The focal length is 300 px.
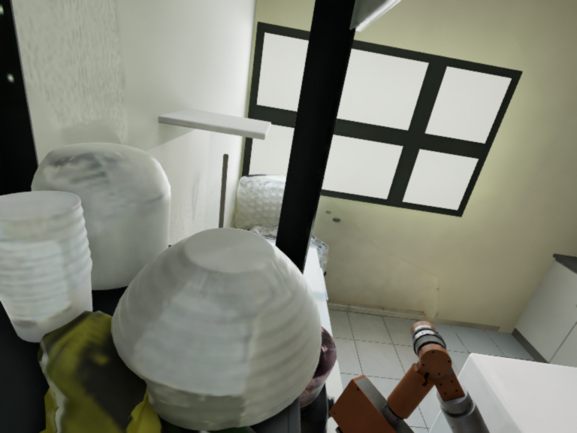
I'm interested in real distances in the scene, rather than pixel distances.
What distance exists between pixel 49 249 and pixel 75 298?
1.51 inches

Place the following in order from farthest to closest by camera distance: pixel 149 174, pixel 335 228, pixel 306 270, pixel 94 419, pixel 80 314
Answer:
pixel 335 228 → pixel 306 270 → pixel 149 174 → pixel 80 314 → pixel 94 419

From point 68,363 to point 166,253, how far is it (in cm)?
7.2

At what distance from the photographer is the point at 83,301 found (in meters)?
0.189

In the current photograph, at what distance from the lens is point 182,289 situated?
157 millimetres

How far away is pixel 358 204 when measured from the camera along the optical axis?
230.4 cm

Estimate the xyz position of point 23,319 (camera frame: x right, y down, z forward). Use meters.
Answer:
(-0.150, 0.058, 0.170)

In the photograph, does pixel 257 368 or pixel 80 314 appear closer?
pixel 257 368

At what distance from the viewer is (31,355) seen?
6.89 inches

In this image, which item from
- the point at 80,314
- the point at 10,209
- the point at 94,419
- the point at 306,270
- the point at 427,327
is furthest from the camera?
the point at 306,270

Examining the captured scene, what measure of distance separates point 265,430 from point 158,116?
64.6 cm

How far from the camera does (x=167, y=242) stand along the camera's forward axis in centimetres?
25.9

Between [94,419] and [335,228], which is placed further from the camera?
[335,228]

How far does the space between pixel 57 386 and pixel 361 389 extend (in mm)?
506

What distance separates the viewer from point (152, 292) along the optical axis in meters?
0.163

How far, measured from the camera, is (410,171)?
2176 millimetres

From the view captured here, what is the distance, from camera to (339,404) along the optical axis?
0.556 metres

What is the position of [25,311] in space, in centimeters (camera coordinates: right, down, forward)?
(-14.7, 5.3, 16.8)

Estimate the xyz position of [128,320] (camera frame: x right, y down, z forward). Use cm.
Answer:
(-8.6, 5.6, 16.2)

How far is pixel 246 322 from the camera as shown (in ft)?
0.504

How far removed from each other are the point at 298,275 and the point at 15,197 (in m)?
0.174

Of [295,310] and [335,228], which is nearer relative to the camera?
[295,310]

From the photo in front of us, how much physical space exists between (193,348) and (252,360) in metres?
0.030
